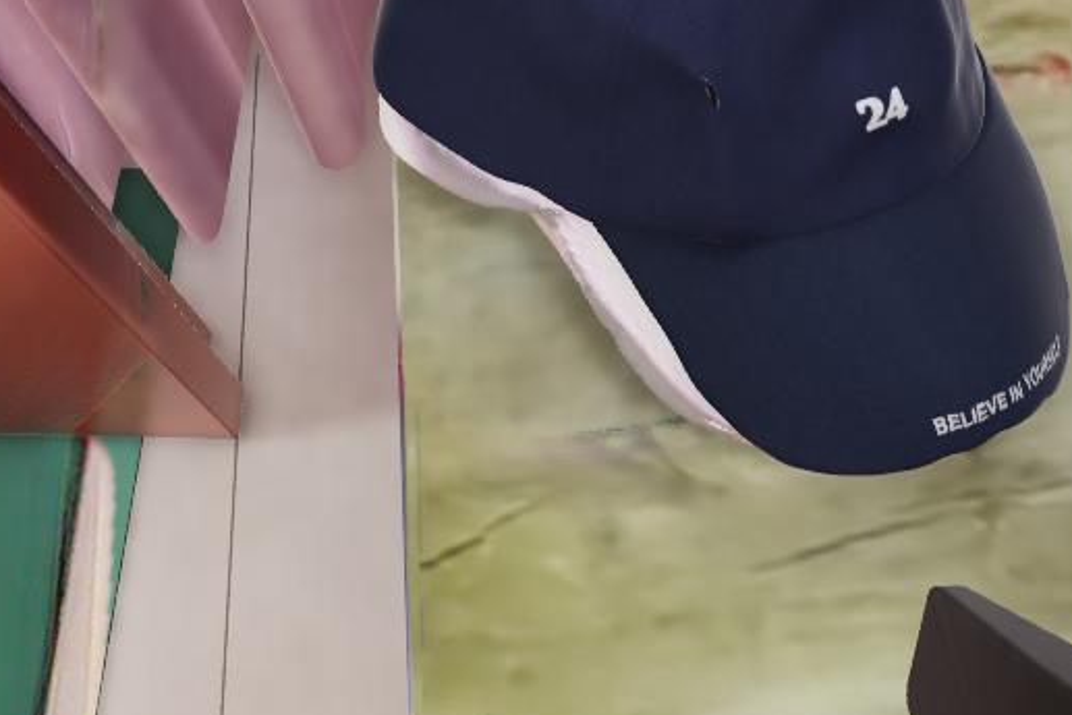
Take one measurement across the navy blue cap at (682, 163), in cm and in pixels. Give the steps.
Actual size ≈ 19.5 cm
Opposite edges: (468, 163), (1036, 163)
Size in pixels = 1036 - 468 = 568 px
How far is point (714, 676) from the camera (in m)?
0.41
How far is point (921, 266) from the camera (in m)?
0.38
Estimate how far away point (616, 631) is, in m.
0.42
